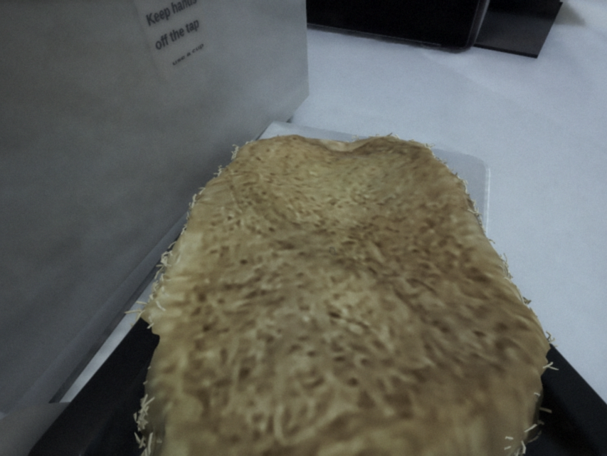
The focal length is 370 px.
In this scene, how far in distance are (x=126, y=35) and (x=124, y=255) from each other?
5.8 centimetres

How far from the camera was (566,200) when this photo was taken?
163 mm

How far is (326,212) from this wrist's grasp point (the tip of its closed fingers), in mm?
27

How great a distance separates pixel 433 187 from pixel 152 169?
0.08m

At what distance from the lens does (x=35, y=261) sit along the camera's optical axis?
8.6 cm

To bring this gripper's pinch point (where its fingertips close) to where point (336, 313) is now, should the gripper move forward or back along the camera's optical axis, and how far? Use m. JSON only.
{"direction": "back", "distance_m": 0.022}

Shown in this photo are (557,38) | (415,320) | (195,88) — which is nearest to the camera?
(415,320)

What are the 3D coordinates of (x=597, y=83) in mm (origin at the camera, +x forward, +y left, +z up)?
(235, -198, 98)

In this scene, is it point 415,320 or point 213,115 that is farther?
point 213,115

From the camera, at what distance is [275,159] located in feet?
0.38

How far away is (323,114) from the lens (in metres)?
0.22

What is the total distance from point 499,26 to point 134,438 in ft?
1.20

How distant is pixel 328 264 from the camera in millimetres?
78

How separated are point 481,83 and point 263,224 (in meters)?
0.22

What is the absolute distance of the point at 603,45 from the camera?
0.27 meters

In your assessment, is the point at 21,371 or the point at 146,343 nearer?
the point at 146,343

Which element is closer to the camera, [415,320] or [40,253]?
[415,320]

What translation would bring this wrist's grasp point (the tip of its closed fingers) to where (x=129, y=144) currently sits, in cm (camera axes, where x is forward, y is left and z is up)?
(1.3, 5.4, 4.5)

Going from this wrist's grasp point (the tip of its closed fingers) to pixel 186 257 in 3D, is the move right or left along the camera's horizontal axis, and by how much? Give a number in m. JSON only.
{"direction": "left", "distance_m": 0.033}

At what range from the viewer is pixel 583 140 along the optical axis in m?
0.19

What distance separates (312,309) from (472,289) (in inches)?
1.22

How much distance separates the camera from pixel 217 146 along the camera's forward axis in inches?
5.41

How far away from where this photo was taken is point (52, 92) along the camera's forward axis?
0.08 m

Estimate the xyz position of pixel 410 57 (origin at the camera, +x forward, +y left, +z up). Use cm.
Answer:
(26.9, -8.1, 12.7)

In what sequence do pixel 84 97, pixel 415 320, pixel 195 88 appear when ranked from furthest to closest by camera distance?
pixel 195 88
pixel 84 97
pixel 415 320

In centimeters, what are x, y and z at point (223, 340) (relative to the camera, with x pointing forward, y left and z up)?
(6.4, 1.4, -2.0)
